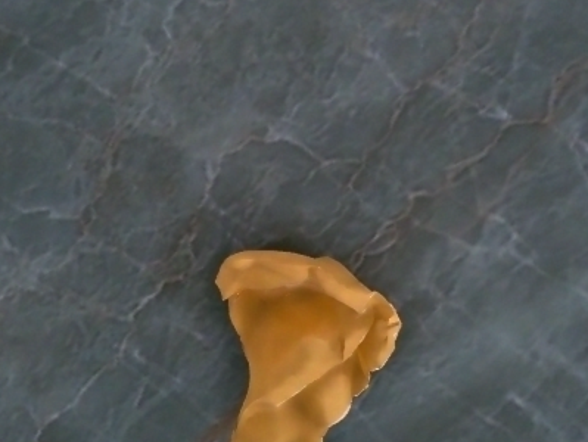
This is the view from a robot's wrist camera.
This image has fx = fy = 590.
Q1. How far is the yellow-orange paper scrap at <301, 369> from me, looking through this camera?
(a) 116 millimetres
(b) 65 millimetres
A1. (a)

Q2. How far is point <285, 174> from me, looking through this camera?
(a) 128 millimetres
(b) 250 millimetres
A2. (a)

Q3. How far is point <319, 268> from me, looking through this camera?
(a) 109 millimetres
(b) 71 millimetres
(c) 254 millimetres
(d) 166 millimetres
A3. (a)

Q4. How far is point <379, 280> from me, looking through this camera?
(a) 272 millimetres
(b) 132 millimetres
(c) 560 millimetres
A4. (b)

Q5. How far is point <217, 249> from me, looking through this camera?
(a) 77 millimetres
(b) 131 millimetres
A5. (b)

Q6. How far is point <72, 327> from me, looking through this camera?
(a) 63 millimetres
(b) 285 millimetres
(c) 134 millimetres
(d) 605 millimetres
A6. (c)

